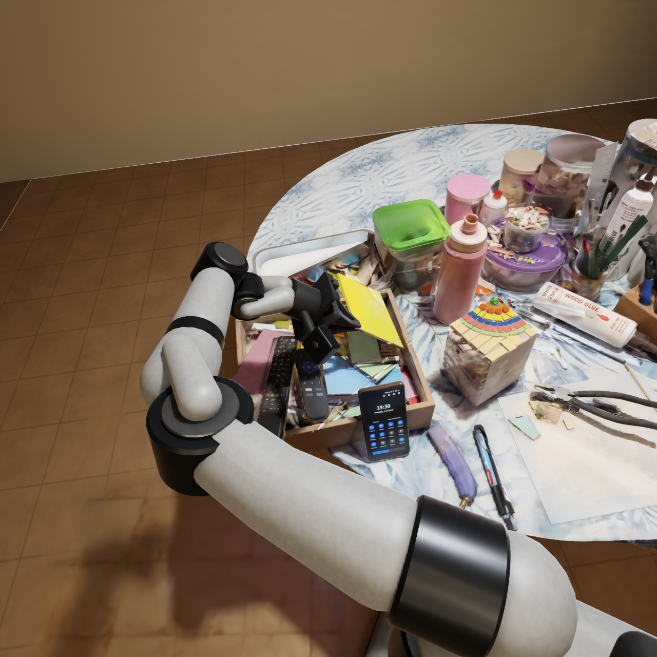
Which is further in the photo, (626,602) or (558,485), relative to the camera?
(626,602)

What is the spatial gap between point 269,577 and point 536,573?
129.7 cm

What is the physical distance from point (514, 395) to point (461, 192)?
49.6 centimetres

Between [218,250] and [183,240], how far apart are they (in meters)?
1.98

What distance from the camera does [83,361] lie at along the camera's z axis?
1958 mm

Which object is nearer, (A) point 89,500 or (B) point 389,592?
(B) point 389,592

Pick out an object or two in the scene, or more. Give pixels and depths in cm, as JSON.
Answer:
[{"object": "yellow rectangular sheet", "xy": [372, 316], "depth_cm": 79.4}, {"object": "dark grey pliers", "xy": [561, 391], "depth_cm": 79.0}, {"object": "mosaic topped block", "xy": [499, 351], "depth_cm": 70.5}, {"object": "white glue bottle", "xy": [593, 312], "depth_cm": 86.0}]

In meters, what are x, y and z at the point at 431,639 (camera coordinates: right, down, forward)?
(0.065, 0.197, 0.276)

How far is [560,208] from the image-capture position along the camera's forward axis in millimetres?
1016

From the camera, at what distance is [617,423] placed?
30.55 inches

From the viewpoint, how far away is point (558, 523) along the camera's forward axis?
0.69 metres

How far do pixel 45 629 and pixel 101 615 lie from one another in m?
0.17

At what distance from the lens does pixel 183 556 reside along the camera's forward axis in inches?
55.98

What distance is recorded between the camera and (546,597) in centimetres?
26.2

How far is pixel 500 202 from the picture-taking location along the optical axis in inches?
39.49

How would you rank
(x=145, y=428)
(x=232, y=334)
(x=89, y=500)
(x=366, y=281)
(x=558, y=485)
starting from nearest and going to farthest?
1. (x=558, y=485)
2. (x=366, y=281)
3. (x=89, y=500)
4. (x=145, y=428)
5. (x=232, y=334)

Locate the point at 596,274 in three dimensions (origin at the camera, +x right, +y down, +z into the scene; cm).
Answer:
(59.4, -11.9, 96.4)

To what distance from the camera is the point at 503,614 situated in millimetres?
260
